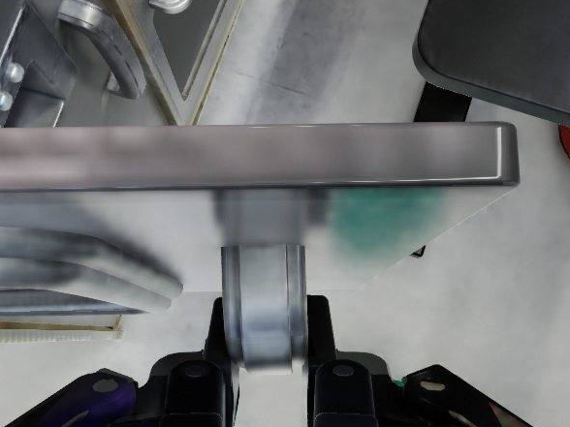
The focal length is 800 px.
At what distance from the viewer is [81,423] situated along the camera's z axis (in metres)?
0.16

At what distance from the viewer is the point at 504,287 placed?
1.10m

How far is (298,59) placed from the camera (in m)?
1.15

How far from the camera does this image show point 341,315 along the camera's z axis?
3.579ft

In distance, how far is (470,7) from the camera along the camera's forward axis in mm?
414

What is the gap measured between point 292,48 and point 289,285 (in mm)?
1008

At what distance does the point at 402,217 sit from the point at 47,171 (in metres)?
0.06

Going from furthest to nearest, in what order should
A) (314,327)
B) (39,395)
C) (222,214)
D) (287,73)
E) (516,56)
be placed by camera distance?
(287,73) → (39,395) → (516,56) → (314,327) → (222,214)

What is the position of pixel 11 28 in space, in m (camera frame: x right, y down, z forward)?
(-0.158, -0.107, 0.458)

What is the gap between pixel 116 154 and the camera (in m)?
0.11

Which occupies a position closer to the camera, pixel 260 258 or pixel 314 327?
pixel 260 258

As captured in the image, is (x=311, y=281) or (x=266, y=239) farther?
(x=311, y=281)

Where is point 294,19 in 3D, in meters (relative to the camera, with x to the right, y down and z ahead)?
(0.013, -0.281, 1.154)

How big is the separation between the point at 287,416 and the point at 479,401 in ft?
3.08

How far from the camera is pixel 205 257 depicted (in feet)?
0.64

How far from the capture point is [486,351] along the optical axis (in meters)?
1.09

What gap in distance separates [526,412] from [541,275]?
7.40 inches
